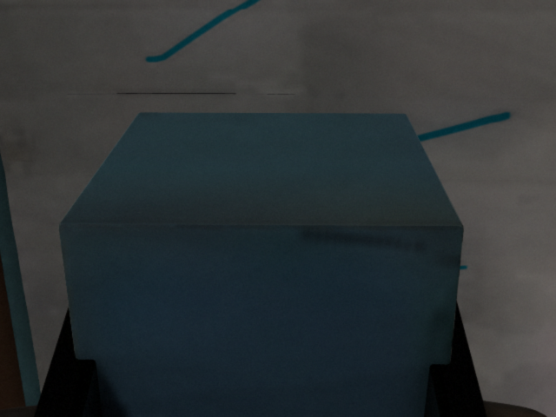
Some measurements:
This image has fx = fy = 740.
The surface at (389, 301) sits 0.112 m from the camera.
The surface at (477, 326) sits 0.262 m from the camera.
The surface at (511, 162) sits 0.236 m from the camera.
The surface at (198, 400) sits 0.120 m from the camera.
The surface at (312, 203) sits 0.115 m from the camera.
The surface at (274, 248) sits 0.109 m from the camera.
